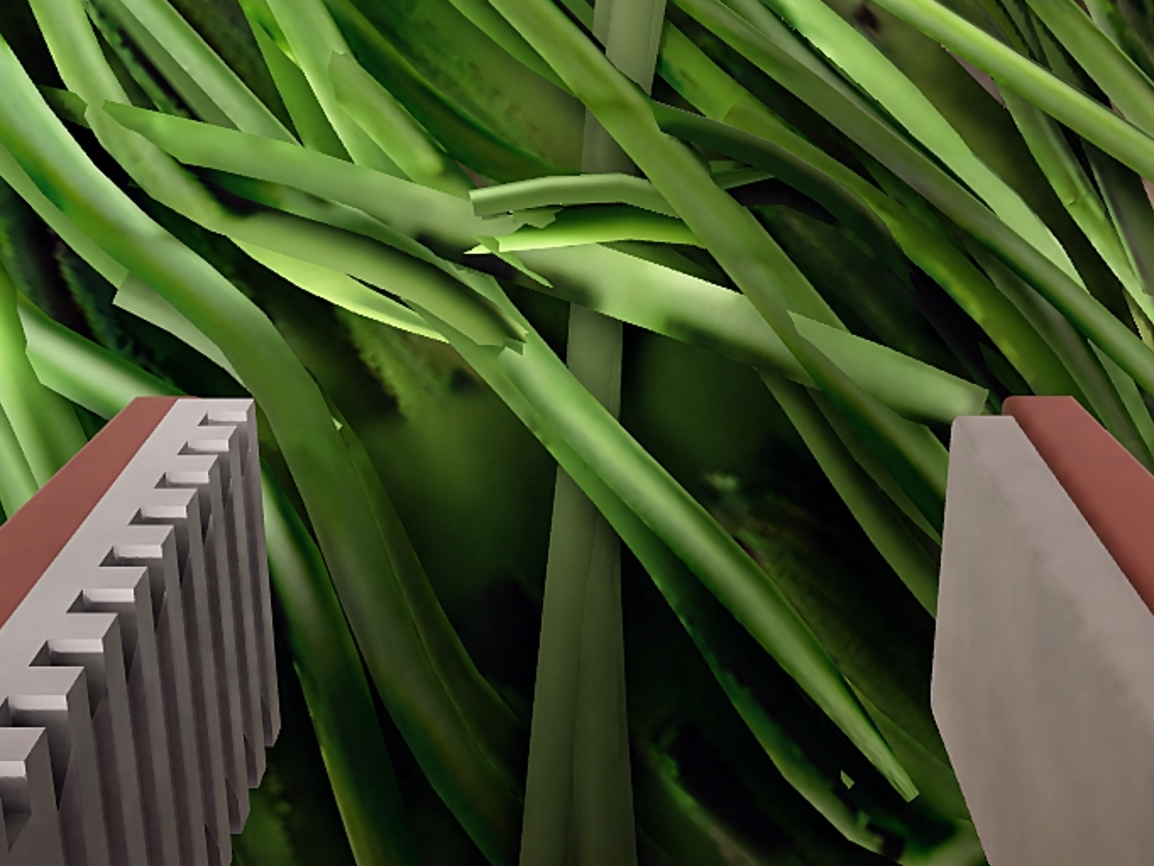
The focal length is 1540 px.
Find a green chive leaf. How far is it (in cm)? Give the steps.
Pixel: (591, 286)
Opposite edges: (103, 106), (784, 343)
Span in the image = sqrt((784 - 103)**2 + (343 - 106)**2) = 721 px
Actual span ~ 6.9 cm
Depth = focal length * actual span / span in the image = 1540 * 6.9 / 721 = 14.7 cm
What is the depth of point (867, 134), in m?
0.150
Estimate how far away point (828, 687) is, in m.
0.135
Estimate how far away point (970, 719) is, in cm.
7.8
